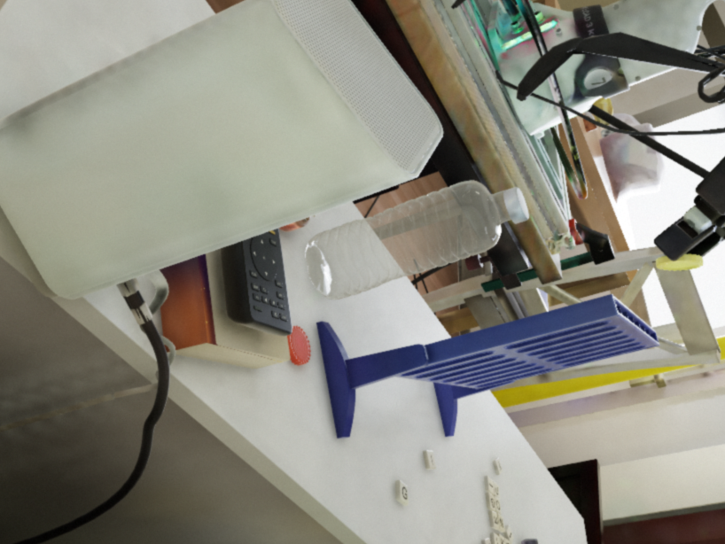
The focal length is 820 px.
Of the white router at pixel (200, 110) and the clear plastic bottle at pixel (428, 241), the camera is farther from the clear plastic bottle.
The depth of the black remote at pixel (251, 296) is 53 centimeters.
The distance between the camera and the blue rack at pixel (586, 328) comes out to 66 centimeters.
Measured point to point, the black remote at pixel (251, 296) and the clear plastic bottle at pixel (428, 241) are 20 centimeters apart.
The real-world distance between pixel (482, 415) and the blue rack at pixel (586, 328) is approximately 44 centimeters.
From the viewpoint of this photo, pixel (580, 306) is 63 centimeters away.
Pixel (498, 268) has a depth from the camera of 127 centimeters.
